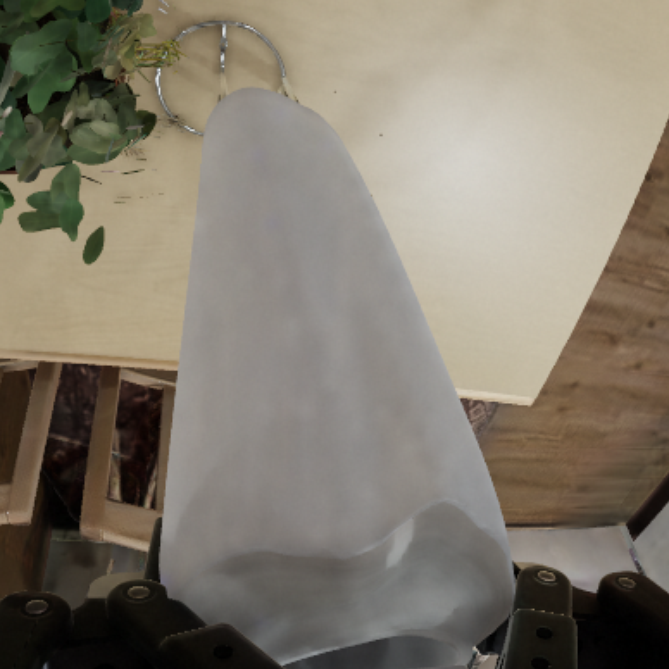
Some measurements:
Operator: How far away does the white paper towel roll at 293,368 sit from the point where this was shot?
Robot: 5.2 inches
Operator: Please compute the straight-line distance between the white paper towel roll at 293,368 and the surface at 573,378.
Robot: 79.5 inches
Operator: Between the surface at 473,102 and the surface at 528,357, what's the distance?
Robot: 15.1 inches
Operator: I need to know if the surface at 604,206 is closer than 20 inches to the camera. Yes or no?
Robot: No
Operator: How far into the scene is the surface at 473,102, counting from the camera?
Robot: 25.6 inches
